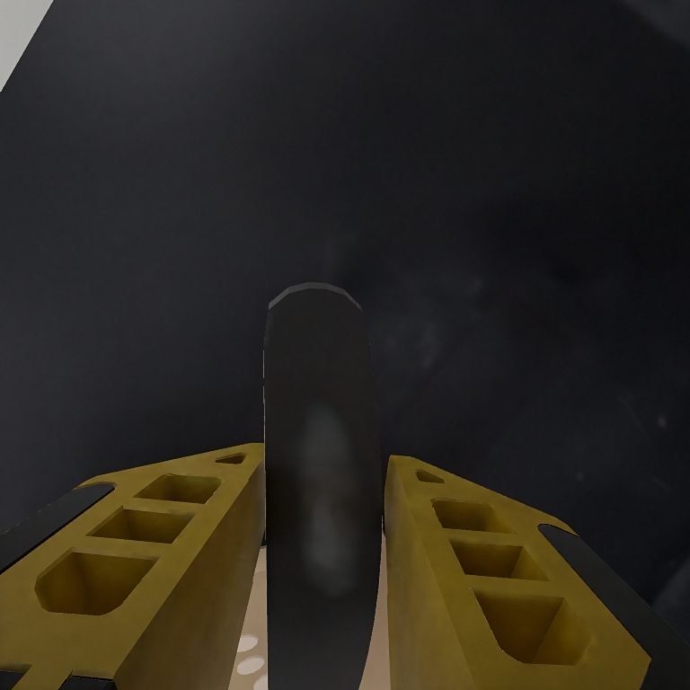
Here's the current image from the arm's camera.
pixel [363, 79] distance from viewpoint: 13.8 cm
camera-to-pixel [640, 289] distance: 14.6 cm
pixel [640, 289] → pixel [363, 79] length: 11.8 cm
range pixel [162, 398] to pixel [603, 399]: 15.5 cm
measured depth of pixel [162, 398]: 14.7 cm
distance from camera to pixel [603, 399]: 14.9 cm
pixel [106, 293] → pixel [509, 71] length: 15.4 cm
